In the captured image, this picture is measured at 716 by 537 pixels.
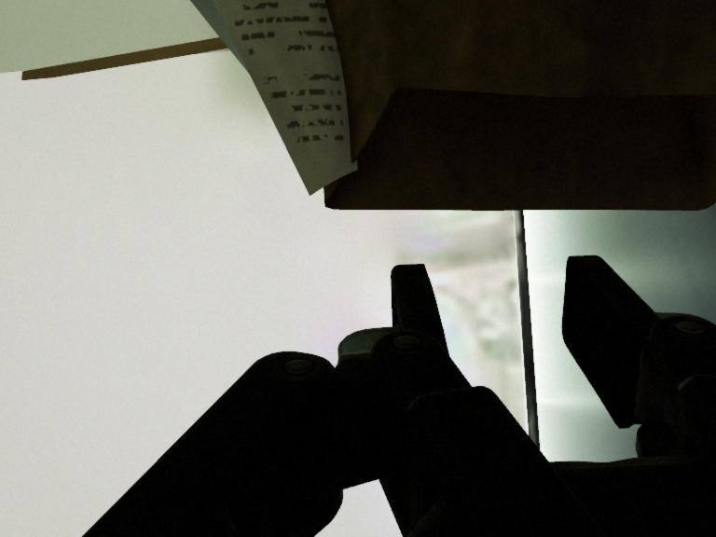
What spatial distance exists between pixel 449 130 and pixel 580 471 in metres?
0.207

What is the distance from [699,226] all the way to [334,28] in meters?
0.314

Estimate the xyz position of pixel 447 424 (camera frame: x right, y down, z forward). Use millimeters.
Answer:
(11, 20, 95)

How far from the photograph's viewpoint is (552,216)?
4.035 ft

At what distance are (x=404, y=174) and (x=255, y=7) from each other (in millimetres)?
80

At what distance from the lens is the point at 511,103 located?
293 mm

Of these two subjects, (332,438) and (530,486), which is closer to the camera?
(530,486)

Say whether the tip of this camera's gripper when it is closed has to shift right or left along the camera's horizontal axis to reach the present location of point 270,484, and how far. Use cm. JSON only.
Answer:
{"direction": "left", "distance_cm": 4.6}

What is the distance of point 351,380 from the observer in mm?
125

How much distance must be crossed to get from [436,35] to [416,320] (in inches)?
4.83

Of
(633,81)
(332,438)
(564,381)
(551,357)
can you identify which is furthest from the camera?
(551,357)

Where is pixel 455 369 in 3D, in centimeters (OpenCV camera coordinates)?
(1.5, 1.6, 11.5)

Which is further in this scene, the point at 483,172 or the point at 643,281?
the point at 643,281

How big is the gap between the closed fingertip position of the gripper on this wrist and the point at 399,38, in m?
0.096

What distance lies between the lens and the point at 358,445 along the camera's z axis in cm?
12.1

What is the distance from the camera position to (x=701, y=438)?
0.096m

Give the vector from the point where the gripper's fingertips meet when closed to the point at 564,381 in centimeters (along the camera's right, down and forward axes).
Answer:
(29.7, 17.3, 101.4)

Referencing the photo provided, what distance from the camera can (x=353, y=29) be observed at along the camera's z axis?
0.251m

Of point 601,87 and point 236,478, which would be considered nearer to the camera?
point 236,478

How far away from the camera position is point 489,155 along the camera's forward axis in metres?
0.286

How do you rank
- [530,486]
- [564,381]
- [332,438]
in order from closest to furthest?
[530,486]
[332,438]
[564,381]

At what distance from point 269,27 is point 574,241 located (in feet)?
2.651

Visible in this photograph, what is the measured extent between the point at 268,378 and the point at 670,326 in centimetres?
6.8

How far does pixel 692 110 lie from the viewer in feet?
0.958

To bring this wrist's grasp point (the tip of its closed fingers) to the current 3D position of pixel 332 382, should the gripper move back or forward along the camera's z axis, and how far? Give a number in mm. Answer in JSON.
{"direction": "back", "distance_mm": 55}

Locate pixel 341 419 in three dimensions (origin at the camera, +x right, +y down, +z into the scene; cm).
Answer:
(-0.3, 2.4, 11.8)

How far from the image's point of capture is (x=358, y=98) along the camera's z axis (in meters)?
0.251
